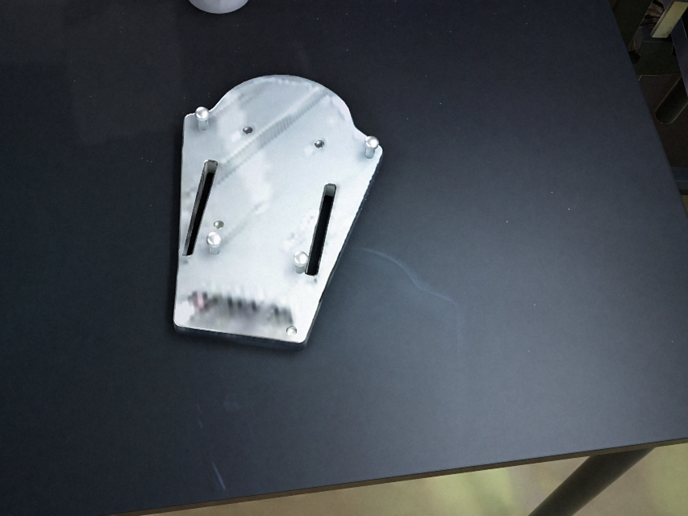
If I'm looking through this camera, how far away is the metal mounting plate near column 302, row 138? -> 0.869 meters
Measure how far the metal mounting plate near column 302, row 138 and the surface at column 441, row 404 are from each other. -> 0.281 meters
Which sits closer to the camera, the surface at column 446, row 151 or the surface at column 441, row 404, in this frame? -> the surface at column 441, row 404
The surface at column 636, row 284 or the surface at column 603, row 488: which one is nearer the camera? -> the surface at column 636, row 284
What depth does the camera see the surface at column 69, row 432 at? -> 0.743 meters
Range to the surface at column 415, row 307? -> 0.820 meters
